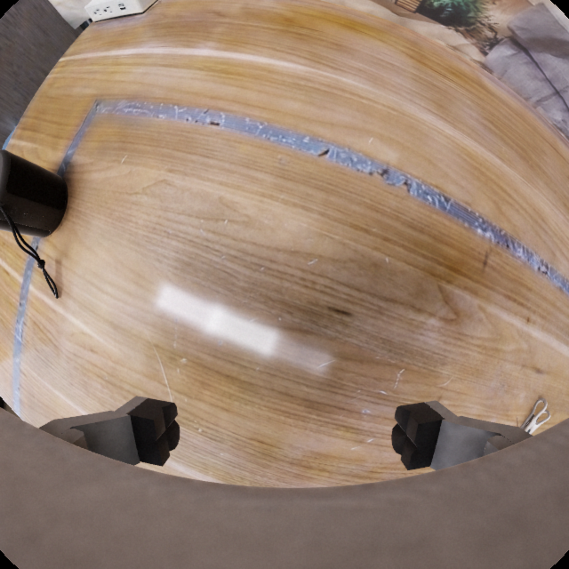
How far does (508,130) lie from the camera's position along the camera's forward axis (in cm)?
22.3

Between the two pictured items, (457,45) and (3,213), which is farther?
(457,45)

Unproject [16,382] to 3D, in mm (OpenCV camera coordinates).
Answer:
(-389, 142, 230)

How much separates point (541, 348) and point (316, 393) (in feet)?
0.982

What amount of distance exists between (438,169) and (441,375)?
0.207 meters

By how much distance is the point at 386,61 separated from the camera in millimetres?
226

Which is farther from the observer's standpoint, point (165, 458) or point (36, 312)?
point (36, 312)

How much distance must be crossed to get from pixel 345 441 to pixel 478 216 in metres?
0.266

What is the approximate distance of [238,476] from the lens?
0.741 ft

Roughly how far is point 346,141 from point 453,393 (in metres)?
0.274

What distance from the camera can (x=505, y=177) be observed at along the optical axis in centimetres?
22.4

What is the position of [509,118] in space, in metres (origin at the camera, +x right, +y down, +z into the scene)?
(0.308, -0.227, 0.223)

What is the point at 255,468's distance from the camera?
0.226m

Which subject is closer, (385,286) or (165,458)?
(165,458)

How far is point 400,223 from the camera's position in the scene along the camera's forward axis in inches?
8.86

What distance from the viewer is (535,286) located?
223 mm

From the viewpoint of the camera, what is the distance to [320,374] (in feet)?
0.740

